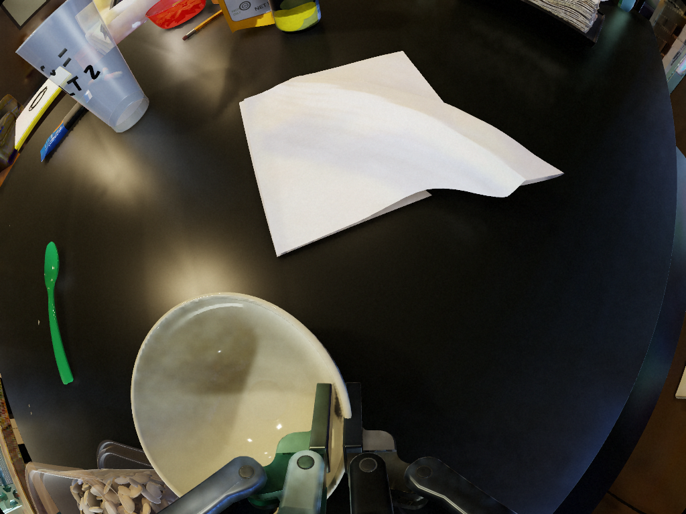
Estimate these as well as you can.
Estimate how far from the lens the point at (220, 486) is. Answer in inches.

The camera is 2.6 inches from the point at (220, 486).

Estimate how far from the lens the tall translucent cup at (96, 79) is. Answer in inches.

The camera is 7.1 inches from the tall translucent cup at (96, 79).

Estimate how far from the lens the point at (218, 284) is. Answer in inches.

The camera is 7.5 inches from the point at (218, 284).

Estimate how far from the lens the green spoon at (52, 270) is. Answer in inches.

The camera is 8.3 inches from the green spoon at (52, 270).

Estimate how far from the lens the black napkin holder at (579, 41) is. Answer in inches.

The camera is 8.7 inches from the black napkin holder at (579, 41).

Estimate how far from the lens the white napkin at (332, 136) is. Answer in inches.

The camera is 8.1 inches from the white napkin at (332, 136).

